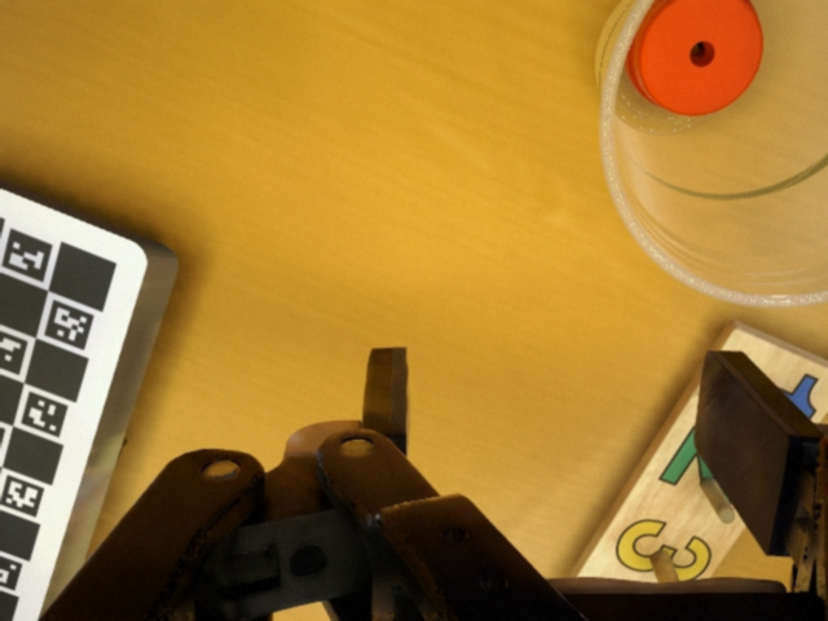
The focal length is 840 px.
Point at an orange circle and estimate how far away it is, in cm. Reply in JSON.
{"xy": [683, 25], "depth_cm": 25.3}
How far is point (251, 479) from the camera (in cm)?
11.1
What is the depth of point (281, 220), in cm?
30.9
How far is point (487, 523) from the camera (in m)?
0.10
